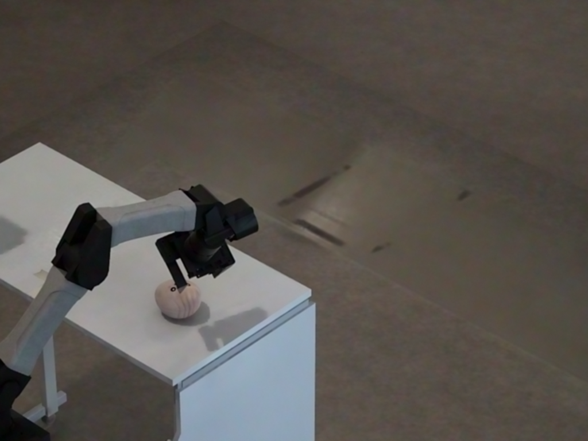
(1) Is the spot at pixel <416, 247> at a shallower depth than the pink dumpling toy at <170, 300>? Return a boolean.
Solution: False
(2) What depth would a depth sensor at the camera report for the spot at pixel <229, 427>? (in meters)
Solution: 4.61
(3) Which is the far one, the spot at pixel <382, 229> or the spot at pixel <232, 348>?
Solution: spot at pixel <382, 229>
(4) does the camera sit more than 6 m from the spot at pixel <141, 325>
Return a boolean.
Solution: False
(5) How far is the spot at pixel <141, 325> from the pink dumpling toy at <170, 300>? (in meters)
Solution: 0.08
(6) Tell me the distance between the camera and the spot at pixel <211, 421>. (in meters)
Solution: 4.55
